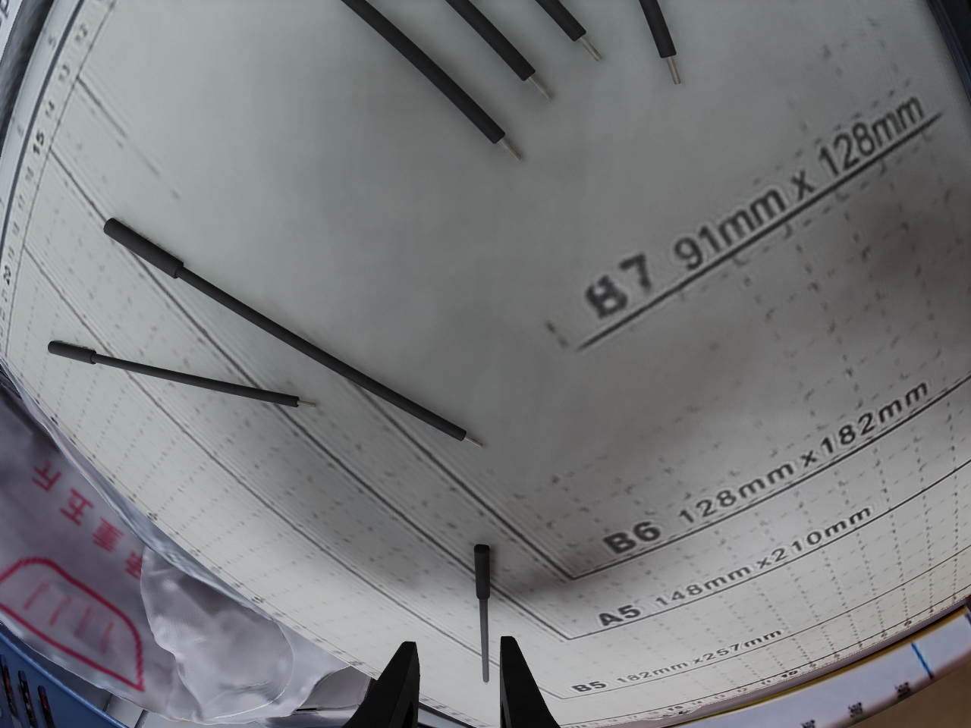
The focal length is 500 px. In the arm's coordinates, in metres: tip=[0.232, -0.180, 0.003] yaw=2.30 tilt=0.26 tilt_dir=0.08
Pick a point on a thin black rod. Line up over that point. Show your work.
Thin black rod: at (484, 568)
Spot straight below the gripper: (471, 593)
Error right in the image ≈ 0.004 m
Error up in the image ≈ 0.018 m
Image right, in the arm's axes = (cos(yaw), sin(yaw)) = (cos(2.30), sin(2.30)) = (-0.666, 0.746)
Image up, in the arm's axes = (-sin(yaw), cos(yaw)) = (-0.746, -0.666)
Move = error right × image right + error up × image up = 0.004 × (-0.666, 0.746) + 0.018 × (-0.746, -0.666) = (-0.016, -0.009) m
New position = tip + move = (0.232, -0.180) + (-0.016, -0.009) = (0.216, -0.189) m
Distance to move = √((-0.016)² + (-0.009)²) = 0.018 m
Lined up to begin with (within 0.02 m)? 0.018 < 0.02, so yes
